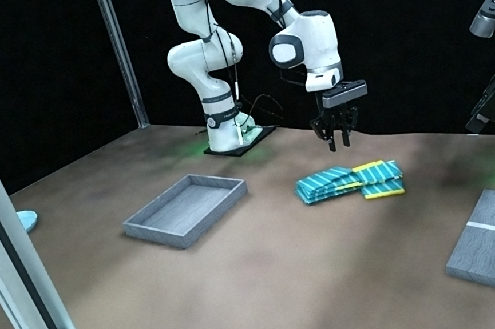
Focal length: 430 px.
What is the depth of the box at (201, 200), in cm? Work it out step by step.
Physical span ~ 29.9 cm
Edge pixels: (149, 240), (231, 178)
Span in pixels = sqrt((231 - 149)**2 + (240 - 178)**2) = 103 px
Distance from the camera = focal length * physical span / span in pixels = 430 * 29.9 / 103 = 124.8 cm
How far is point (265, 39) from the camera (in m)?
1.555
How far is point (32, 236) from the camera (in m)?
1.280
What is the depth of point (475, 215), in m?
0.920
